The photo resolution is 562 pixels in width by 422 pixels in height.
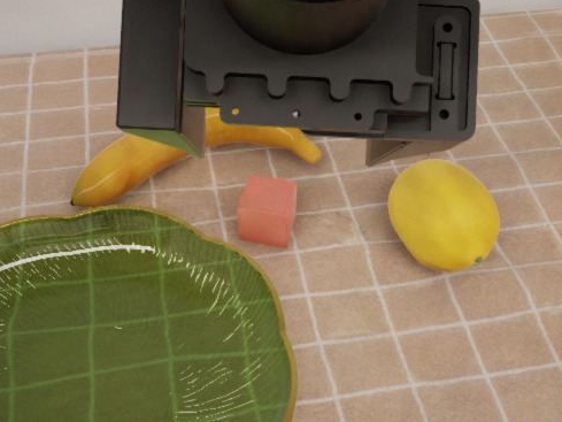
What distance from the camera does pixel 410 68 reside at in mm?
240

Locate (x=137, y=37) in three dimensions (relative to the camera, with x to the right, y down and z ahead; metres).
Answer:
(-0.050, -0.060, 0.261)

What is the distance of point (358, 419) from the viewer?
433mm

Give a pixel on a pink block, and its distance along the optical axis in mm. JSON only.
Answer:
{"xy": [262, 205], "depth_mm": 505}

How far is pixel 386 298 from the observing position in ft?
1.627

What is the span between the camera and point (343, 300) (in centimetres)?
49.5

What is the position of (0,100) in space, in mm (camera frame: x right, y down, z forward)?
(-239, -94, 638)

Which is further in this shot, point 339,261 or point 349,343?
point 339,261

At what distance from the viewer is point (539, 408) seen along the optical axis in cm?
43.9

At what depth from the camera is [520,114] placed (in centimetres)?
63.5

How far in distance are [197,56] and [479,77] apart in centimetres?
48.5

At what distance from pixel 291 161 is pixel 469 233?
0.170 metres

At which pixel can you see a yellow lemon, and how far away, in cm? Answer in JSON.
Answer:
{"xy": [455, 221], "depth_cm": 47.0}

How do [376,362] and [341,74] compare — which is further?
[376,362]

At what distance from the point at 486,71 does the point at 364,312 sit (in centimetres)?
30.1

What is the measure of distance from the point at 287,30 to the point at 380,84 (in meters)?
0.044

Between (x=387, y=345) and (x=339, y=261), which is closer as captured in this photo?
(x=387, y=345)

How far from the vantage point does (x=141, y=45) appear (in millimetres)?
261

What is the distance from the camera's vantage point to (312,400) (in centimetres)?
44.1
